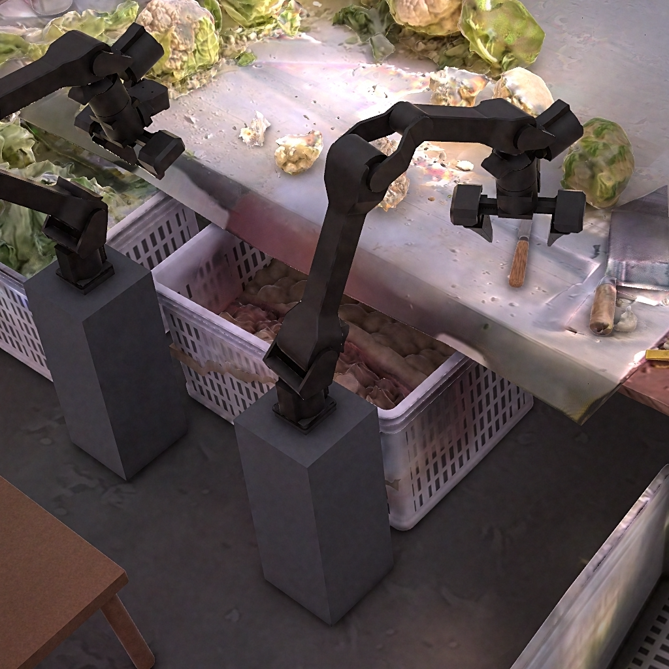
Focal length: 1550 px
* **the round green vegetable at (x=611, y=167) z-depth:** 2.31 m
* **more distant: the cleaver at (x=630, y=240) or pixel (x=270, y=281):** pixel (x=270, y=281)
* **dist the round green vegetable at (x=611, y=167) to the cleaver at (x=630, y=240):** 0.11 m
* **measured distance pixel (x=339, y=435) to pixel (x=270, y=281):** 0.64 m
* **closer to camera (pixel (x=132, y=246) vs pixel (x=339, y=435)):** pixel (x=339, y=435)
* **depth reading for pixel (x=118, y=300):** 2.33 m
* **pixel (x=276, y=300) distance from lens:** 2.61 m
